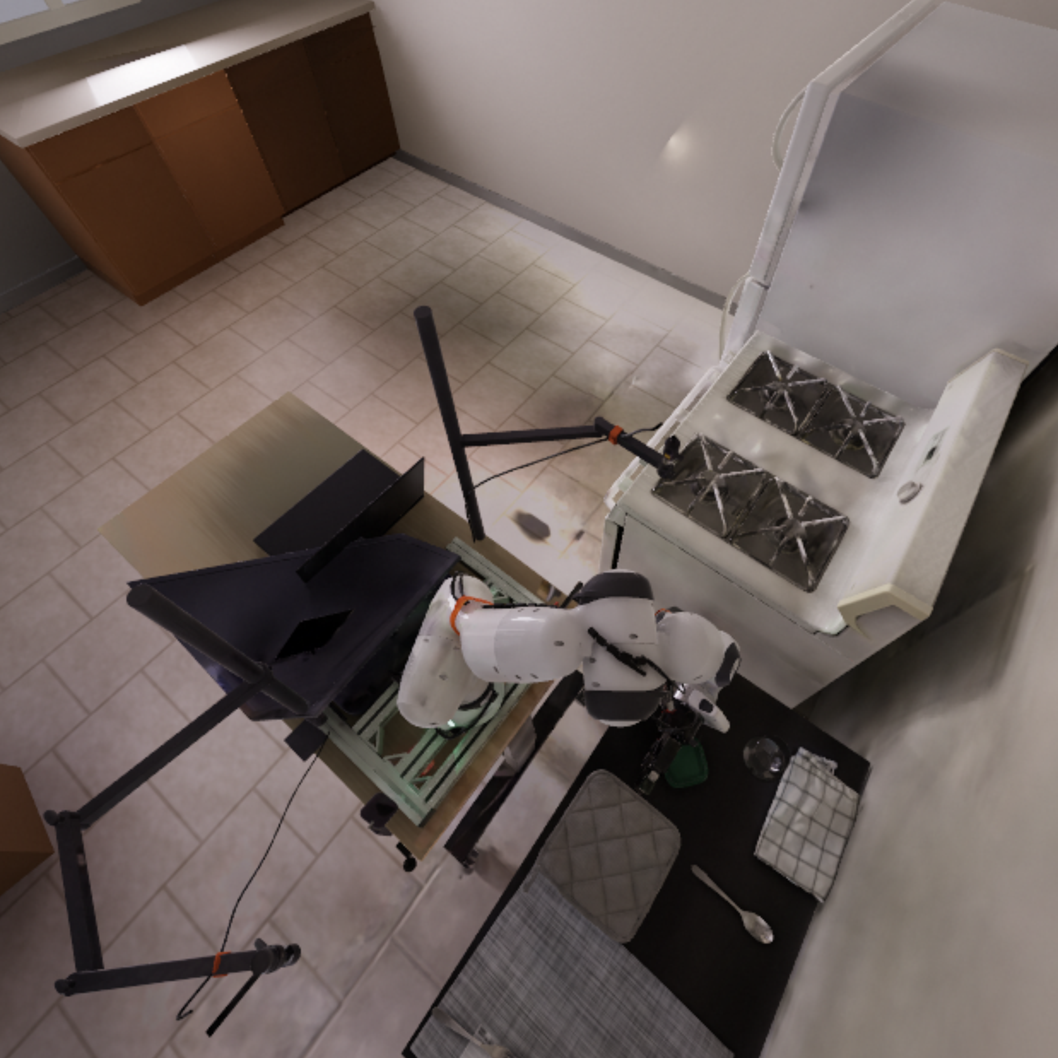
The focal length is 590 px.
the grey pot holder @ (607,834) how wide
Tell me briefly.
Around 214 mm across.
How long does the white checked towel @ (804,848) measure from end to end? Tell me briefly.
Estimated 247 mm.
